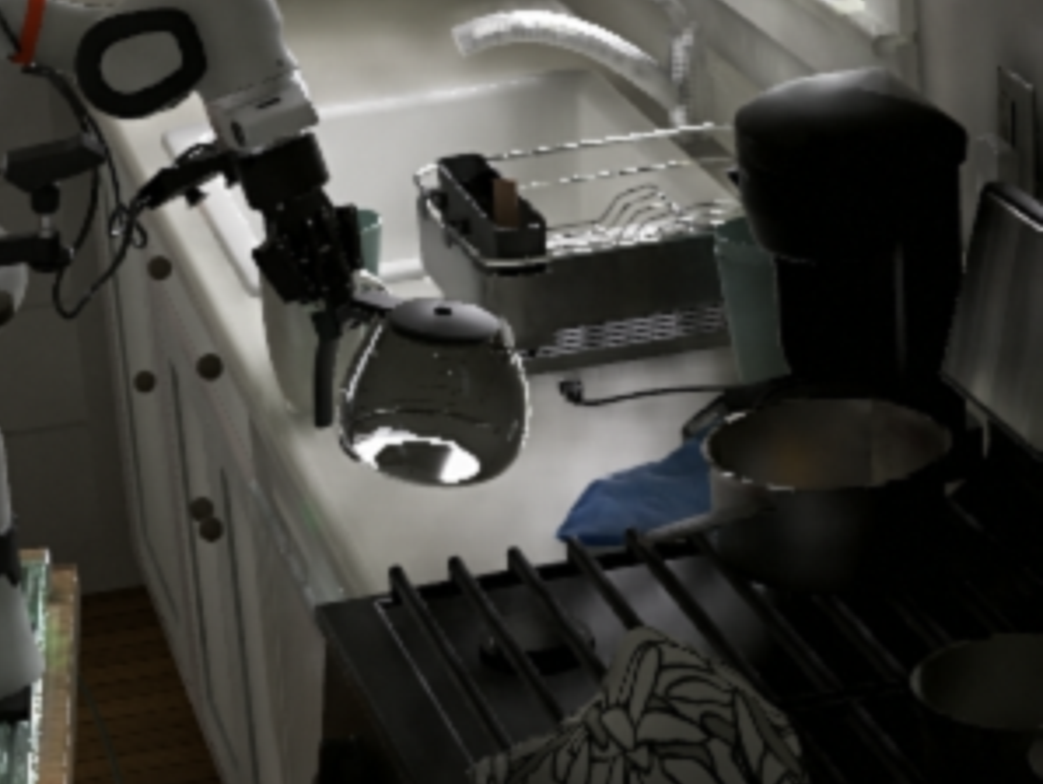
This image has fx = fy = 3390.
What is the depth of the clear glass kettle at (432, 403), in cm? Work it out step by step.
Real size ≈ 16.3 cm
Edges: (432, 297), (432, 485)
Size in the image = 485 − 297 = 188 px
Distance from the camera = focal length × real size ÷ size in the image = 3390 × 16.3 ÷ 188 = 293.9 cm
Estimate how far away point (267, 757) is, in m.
3.86
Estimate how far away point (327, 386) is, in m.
2.93
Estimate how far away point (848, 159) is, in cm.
277.5
